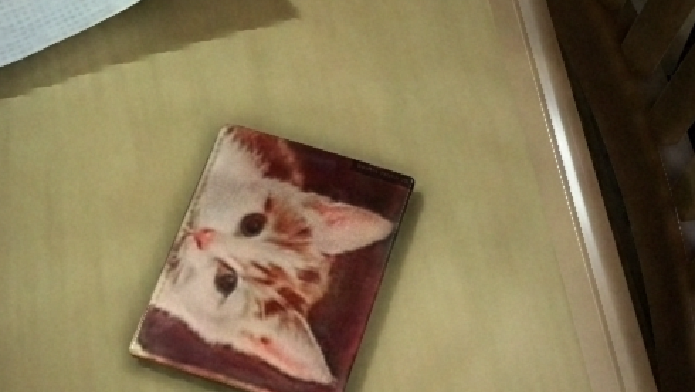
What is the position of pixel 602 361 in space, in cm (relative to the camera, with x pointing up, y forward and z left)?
(-5.9, 56.7, -9.1)

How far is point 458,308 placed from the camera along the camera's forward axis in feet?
1.883

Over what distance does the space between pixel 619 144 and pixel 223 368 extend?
403mm

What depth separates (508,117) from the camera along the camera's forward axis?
0.612 metres

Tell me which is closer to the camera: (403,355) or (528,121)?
(403,355)

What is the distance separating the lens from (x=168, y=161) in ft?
1.956

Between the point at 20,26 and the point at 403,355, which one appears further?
the point at 20,26

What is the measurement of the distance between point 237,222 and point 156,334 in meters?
0.052

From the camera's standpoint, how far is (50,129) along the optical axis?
0.600 m

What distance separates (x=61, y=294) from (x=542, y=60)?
209mm

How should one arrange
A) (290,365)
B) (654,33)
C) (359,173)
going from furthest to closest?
(654,33), (359,173), (290,365)

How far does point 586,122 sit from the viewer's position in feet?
4.646

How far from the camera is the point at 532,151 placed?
60.6cm

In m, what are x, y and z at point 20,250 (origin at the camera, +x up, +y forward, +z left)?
(-0.020, 0.576, 0.119)

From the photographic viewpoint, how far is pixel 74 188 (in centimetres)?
58.9

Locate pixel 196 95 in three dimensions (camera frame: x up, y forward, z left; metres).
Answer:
(0.039, 0.610, 0.058)

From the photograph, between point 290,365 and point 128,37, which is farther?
point 128,37

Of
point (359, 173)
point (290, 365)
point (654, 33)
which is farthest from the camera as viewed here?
point (654, 33)

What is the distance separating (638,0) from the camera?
157.3 cm

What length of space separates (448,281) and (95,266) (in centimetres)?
12.9

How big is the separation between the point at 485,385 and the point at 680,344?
0.286 metres

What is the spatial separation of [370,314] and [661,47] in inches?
13.59

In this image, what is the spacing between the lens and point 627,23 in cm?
89.1
